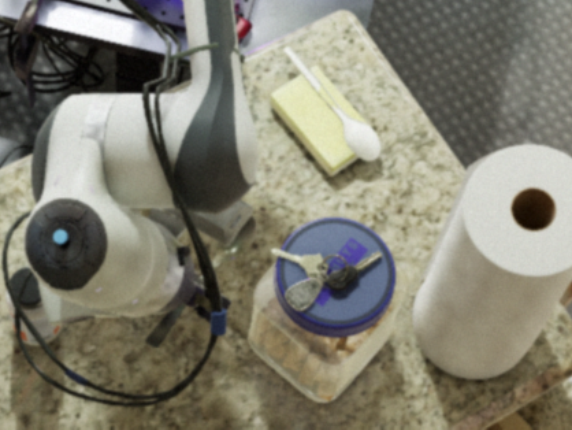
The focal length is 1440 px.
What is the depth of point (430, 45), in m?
2.85
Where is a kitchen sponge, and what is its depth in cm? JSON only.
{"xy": [304, 107], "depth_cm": 161.5}
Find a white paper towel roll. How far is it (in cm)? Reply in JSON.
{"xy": [504, 254], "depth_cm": 126.7}
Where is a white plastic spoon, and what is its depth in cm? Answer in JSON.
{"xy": [359, 137], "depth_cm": 159.2}
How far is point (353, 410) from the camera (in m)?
1.48
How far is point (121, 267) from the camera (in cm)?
113.9
